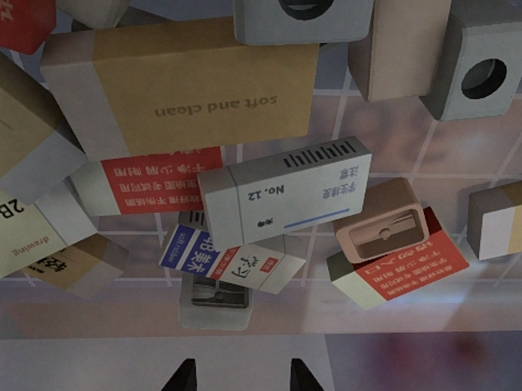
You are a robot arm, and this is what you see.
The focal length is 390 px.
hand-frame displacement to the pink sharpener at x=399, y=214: Right 2.0 inches; up 1.9 inches; forward 0.8 inches
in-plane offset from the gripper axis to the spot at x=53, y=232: Left 2.2 inches; up 1.8 inches
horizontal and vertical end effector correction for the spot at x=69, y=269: Left 2.5 inches; up 0.9 inches
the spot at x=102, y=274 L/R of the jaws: Left
